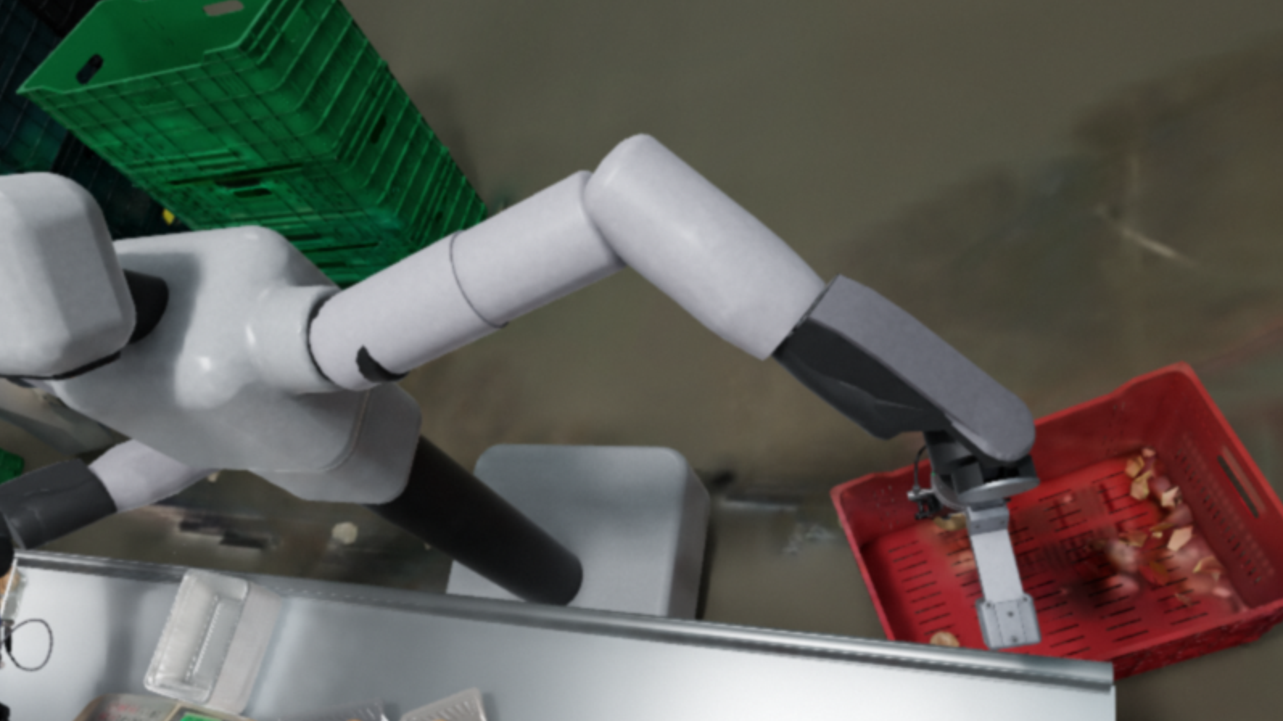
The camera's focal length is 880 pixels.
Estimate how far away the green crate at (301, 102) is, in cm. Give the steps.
Real size ≈ 69.2 cm
Edge pixels: (43, 109), (375, 48)
Size in the image = √((375 − 43)² + (109 − 48)²) = 338 px
Depth = focal length × real size / size in the image = 880 × 69.2 / 338 = 180.2 cm
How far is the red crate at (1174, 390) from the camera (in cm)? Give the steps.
Real size ≈ 45.2 cm
Edge pixels: (1077, 405), (1185, 659)
Size in the image = √((1185 − 1077)² + (659 − 405)²) = 276 px
Depth = focal length × real size / size in the image = 880 × 45.2 / 276 = 144.1 cm
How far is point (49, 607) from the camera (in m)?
1.497
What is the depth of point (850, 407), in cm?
68.0
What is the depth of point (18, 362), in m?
0.697
